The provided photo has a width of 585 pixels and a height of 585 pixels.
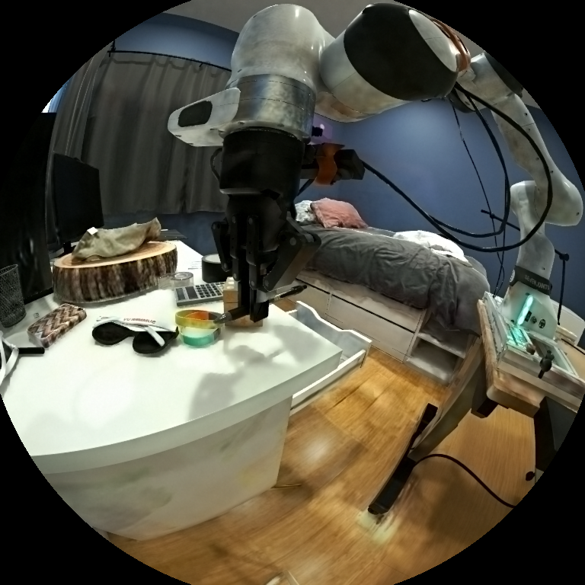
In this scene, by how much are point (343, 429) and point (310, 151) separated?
1.077m

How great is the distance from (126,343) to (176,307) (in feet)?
0.388

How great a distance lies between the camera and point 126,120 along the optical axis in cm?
75.6

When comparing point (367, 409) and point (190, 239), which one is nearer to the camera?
point (367, 409)

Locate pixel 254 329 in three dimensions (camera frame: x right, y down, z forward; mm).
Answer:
(-55, 52, 296)

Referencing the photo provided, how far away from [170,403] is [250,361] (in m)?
0.103

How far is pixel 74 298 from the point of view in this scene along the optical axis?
25.0 cm

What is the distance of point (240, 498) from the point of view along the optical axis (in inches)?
17.35

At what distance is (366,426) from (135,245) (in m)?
1.166

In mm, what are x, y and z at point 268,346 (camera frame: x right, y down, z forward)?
(-30, 69, 262)

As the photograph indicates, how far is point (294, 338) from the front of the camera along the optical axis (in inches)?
11.27

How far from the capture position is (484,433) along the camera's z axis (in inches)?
27.19

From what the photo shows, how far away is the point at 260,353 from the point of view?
24.7 cm

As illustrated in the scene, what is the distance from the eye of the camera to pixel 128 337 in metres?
0.224

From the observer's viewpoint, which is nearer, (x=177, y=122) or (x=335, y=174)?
(x=177, y=122)

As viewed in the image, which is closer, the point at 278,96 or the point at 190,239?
the point at 278,96

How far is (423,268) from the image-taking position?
118.8 cm
